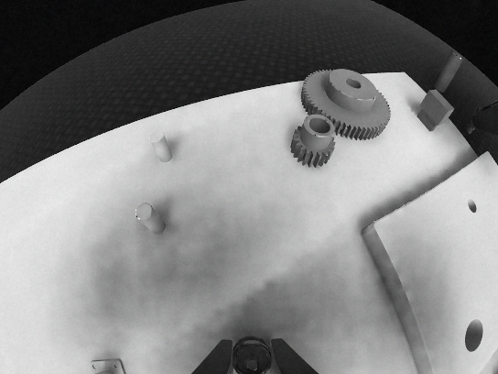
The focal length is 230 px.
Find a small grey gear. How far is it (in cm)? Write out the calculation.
Pixel: (319, 147)
Opposite edges: (293, 134), (335, 147)
Size in pixels = sqrt((335 - 293)^2 + (147 - 134)^2) = 44 px
True size: about 2.2 cm
Distance = focal length * true size / size in pixels = 230 * 2.2 / 44 = 11.5 cm
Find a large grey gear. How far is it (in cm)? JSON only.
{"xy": [353, 89], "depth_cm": 12.2}
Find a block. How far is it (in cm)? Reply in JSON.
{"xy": [439, 112], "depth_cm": 11.8}
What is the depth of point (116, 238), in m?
0.098
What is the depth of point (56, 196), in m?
0.109
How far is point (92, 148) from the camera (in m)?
0.127
